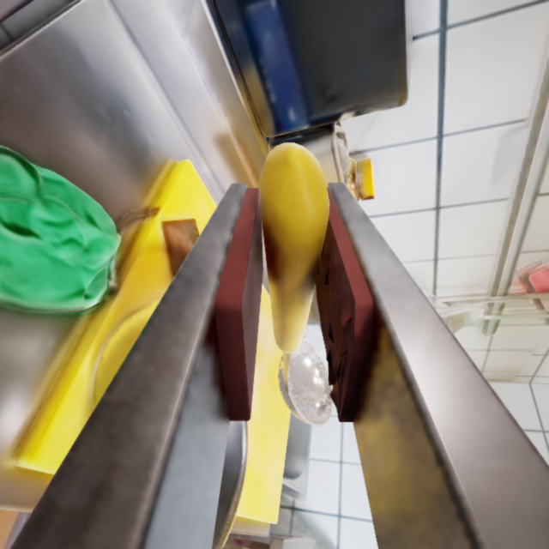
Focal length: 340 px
depth of the surface at (x=288, y=192): 47 millimeters
nearer item, the surface at (x=171, y=177) vs the surface at (x=48, y=310): the surface at (x=48, y=310)
real distance the surface at (x=87, y=363) to the surface at (x=57, y=9): 500 millimeters
viewer distance to the surface at (x=260, y=400): 664 millimeters
